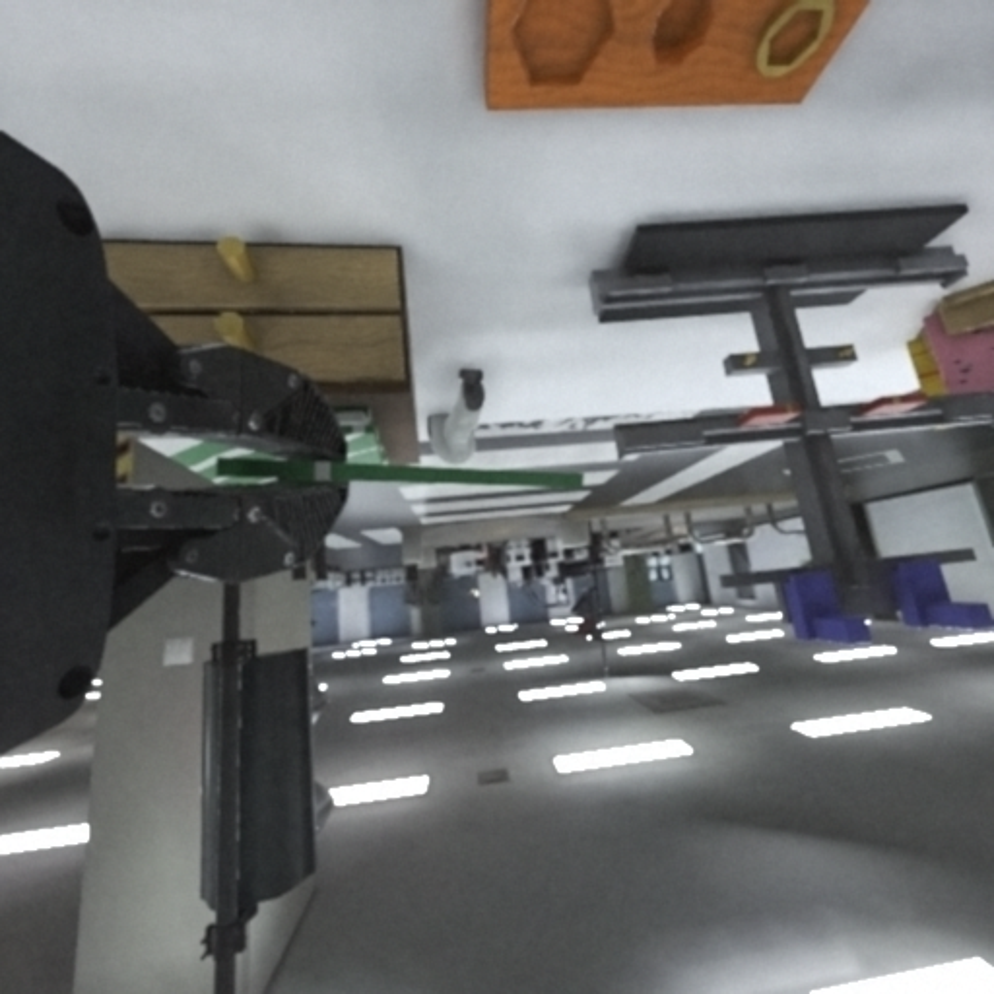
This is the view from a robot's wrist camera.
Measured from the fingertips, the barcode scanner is 13.9 in away.
